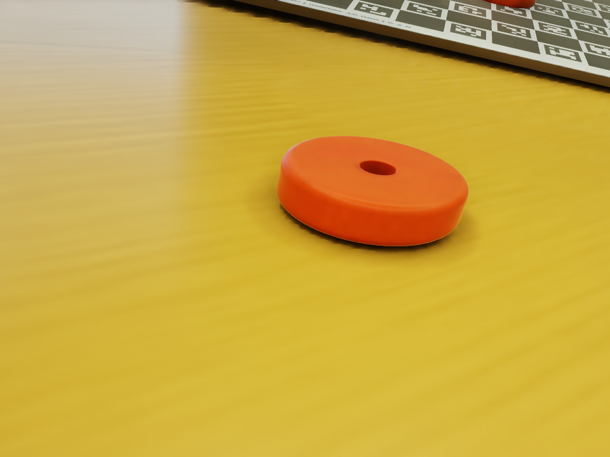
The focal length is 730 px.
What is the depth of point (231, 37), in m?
0.251
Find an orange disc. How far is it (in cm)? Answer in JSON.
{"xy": [337, 183], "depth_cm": 13.3}
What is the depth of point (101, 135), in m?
0.155
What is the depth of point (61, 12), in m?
0.237
